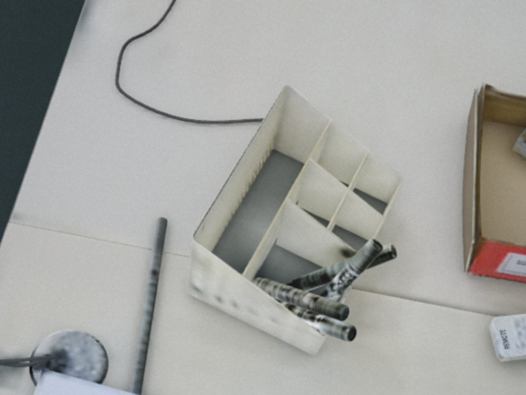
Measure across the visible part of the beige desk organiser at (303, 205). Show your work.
Real span: about 24.0 cm
Opposite edges: (242, 320), (339, 125)
Apparent span = sqrt((339 - 242)^2 + (320 - 125)^2) = 218 px
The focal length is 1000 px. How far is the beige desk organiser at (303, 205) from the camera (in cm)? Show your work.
Depth = focal length * real span / apparent span = 1000 * 24.0 / 218 = 110.1 cm
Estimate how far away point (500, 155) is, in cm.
122.5
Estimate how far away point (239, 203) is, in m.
1.12
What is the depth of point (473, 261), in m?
1.12
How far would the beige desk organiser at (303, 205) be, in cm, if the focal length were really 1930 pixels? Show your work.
Depth = focal length * real span / apparent span = 1930 * 24.0 / 218 = 212.5 cm
